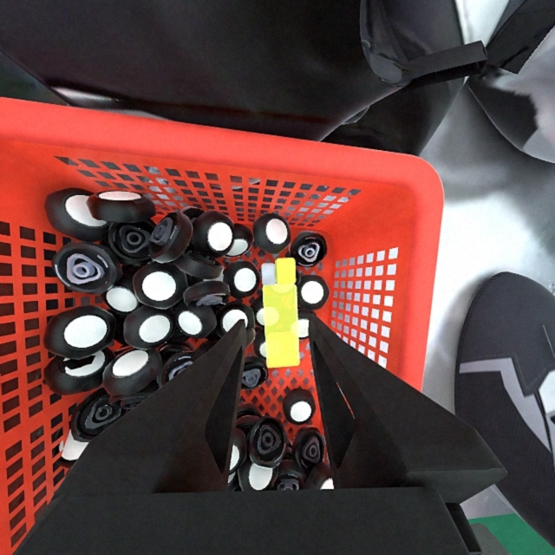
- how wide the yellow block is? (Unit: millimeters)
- approximately 24 millimetres
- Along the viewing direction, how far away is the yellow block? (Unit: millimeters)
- approximately 137 millimetres
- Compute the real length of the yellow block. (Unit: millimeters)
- approximately 80 millimetres
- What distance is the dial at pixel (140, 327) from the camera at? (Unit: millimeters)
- approximately 119 millimetres
